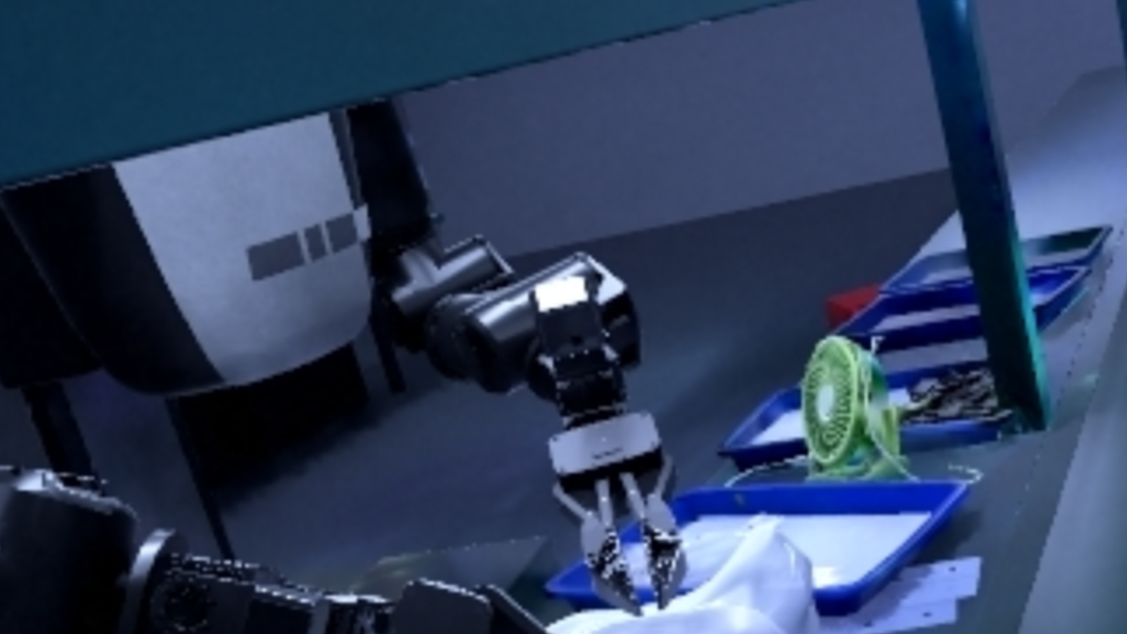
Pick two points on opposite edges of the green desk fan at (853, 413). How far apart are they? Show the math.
Physical span ≈ 14.2 cm
Edges: (849, 340), (858, 482)
Span in the image = √((858 − 849)² + (482 − 340)²) = 142 px
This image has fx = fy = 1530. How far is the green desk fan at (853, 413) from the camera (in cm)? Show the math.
Distance = focal length × physical span ÷ span in the image = 1530 × 14.2 ÷ 142 = 153.0 cm
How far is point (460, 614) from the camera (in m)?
0.78
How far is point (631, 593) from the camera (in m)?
1.03
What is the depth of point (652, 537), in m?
1.06
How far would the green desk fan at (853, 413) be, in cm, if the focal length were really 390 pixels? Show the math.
Distance = focal length × physical span ÷ span in the image = 390 × 14.2 ÷ 142 = 39.0 cm
